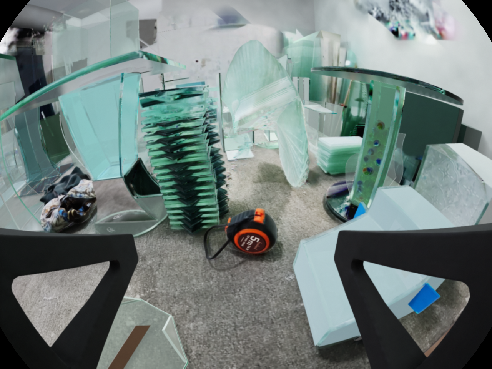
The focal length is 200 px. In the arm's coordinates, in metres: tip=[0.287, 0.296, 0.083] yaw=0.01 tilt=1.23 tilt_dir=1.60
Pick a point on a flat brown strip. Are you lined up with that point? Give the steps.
Flat brown strip: pixel (117, 362)
Going straight down, the gripper lands at: (246, 347)
Error right in the image ≈ -0.147 m
Error up in the image ≈ -0.050 m
Image right, in the arm's axes = (cos(yaw), sin(yaw)) = (cos(0.01), sin(0.01)) = (1.000, 0.010)
Image up, in the arm's axes = (-sin(yaw), cos(yaw)) = (-0.010, 1.000)
Move = error right * image right + error up * image up = -0.147 * (1.000, 0.010) + (-0.050) * (-0.010, 1.000) = (-0.146, -0.051) m
New position = tip + move = (0.287, 0.296) + (-0.146, -0.051) = (0.141, 0.245) m
Length of the move = sqrt((-0.146)^2 + (-0.051)^2) = 0.155 m
Lined up (within 0.02 m)? 0.155 >= 0.02, so no
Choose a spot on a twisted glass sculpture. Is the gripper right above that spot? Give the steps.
Twisted glass sculpture: pixel (260, 89)
Going straight down, the gripper lands at: (246, 347)
Error right in the image ≈ 0.032 m
Error up in the image ≈ 0.308 m
Image right, in the arm's axes = (cos(yaw), sin(yaw)) = (cos(0.01), sin(0.01)) = (1.000, 0.010)
Image up, in the arm's axes = (-sin(yaw), cos(yaw)) = (-0.010, 1.000)
Move = error right * image right + error up * image up = 0.032 * (1.000, 0.010) + 0.308 * (-0.010, 1.000) = (0.029, 0.308) m
New position = tip + move = (0.287, 0.296) + (0.029, 0.308) = (0.316, 0.604) m
Length of the move = sqrt(0.029^2 + 0.308^2) = 0.309 m
Lined up (within 0.02 m)? 0.309 >= 0.02, so no
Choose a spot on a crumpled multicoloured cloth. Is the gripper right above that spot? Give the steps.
Crumpled multicoloured cloth: pixel (74, 211)
Going straight down, the gripper lands at: (246, 347)
Error right in the image ≈ -0.377 m
Error up in the image ≈ 0.188 m
Image right, in the arm's axes = (cos(yaw), sin(yaw)) = (cos(0.01), sin(0.01)) = (1.000, 0.010)
Image up, in the arm's axes = (-sin(yaw), cos(yaw)) = (-0.010, 1.000)
Move = error right * image right + error up * image up = -0.377 * (1.000, 0.010) + 0.188 * (-0.010, 1.000) = (-0.379, 0.184) m
New position = tip + move = (0.287, 0.296) + (-0.379, 0.184) = (-0.092, 0.480) m
Length of the move = sqrt((-0.379)^2 + 0.184^2) = 0.421 m
Lined up (within 0.02 m)? 0.421 >= 0.02, so no
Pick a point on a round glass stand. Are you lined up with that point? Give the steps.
Round glass stand: pixel (341, 198)
Going straight down, the gripper lands at: (246, 347)
Error right in the image ≈ 0.206 m
Error up in the image ≈ 0.270 m
Image right, in the arm's axes = (cos(yaw), sin(yaw)) = (cos(0.01), sin(0.01)) = (1.000, 0.010)
Image up, in the arm's axes = (-sin(yaw), cos(yaw)) = (-0.010, 1.000)
Move = error right * image right + error up * image up = 0.206 * (1.000, 0.010) + 0.270 * (-0.010, 1.000) = (0.203, 0.272) m
New position = tip + move = (0.287, 0.296) + (0.203, 0.272) = (0.490, 0.568) m
Length of the move = sqrt(0.203^2 + 0.272^2) = 0.339 m
Lined up (within 0.02 m)? 0.339 >= 0.02, so no
